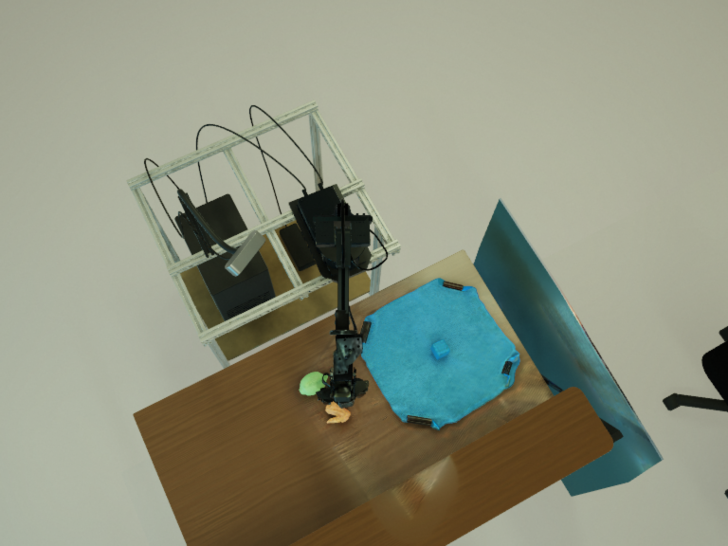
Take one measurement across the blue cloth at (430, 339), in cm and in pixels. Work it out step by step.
True span ≈ 28.3 cm
Edges: (404, 295), (472, 410)
Span in the image = √((472 - 404)² + (410 - 295)²) = 134 px
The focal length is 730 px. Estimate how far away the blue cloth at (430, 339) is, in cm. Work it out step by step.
Distance = focal length × true span / span in the image = 730 × 28.3 / 134 = 154.2 cm
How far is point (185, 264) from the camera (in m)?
1.67
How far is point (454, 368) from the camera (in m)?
1.54
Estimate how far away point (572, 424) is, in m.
1.38
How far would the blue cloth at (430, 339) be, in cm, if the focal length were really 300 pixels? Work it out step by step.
Distance = focal length × true span / span in the image = 300 × 28.3 / 134 = 63.4 cm
